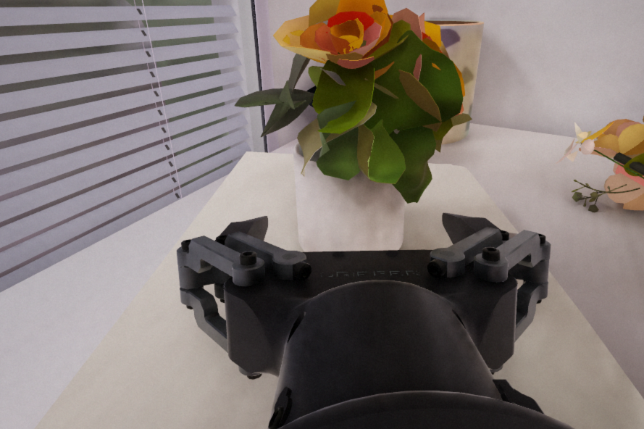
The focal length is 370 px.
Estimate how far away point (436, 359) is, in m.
0.064
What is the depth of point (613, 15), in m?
0.579
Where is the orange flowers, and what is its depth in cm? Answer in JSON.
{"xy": [379, 54], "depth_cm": 17.7}
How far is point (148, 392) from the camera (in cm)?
15.9
